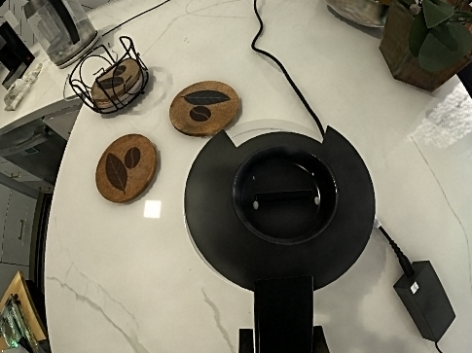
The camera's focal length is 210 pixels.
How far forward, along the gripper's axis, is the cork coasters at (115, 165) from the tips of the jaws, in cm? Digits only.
17.7
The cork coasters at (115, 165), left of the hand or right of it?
left
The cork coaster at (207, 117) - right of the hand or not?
No.
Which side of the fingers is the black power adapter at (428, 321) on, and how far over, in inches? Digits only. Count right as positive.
7.6
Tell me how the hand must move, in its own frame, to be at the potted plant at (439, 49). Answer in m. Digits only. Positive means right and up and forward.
(0.244, 0.233, 0.152)
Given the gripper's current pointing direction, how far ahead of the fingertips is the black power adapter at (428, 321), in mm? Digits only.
27
